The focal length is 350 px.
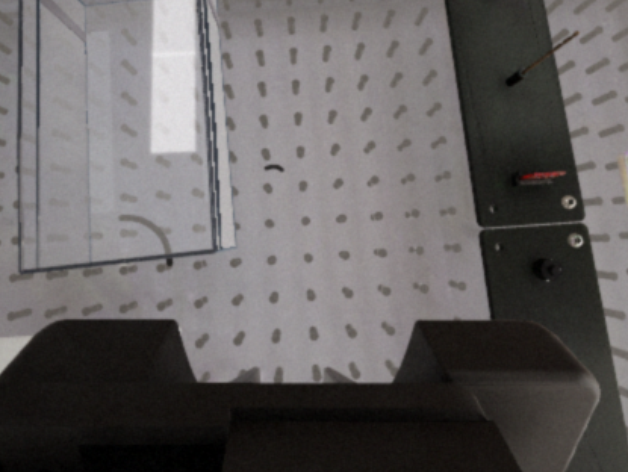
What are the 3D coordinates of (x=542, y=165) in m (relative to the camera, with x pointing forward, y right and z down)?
(0.243, 0.151, -0.055)

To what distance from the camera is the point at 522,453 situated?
56 millimetres

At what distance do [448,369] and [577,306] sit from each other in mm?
248

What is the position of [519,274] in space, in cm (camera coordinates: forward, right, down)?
(24.3, 13.0, 1.7)

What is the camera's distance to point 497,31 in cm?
23.9

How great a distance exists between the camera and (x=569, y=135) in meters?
0.24

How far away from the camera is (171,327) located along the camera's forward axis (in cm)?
5.2

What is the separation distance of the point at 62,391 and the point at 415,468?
0.04 metres

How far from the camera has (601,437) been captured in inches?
9.76

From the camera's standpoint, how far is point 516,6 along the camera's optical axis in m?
0.24

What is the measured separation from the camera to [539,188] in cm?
24.3

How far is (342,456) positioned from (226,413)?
0.01 m

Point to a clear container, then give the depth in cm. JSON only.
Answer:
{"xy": [109, 18], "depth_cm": 22.5}

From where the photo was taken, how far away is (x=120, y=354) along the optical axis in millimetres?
47

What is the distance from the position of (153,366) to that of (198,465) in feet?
0.04
